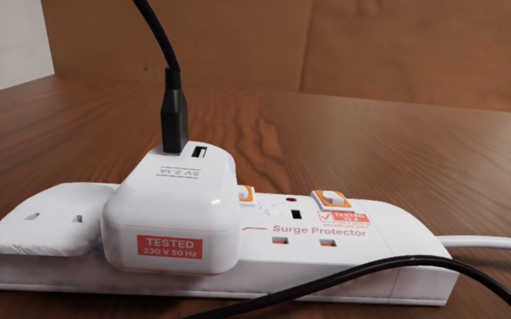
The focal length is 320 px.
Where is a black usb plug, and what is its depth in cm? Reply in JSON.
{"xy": [178, 130], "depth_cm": 13.1}
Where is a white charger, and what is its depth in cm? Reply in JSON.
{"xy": [179, 211], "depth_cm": 10.8}
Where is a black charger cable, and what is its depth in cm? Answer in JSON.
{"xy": [473, 271], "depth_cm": 12.6}
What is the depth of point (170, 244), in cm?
10.9
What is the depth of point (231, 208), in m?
0.114
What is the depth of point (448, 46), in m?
0.543
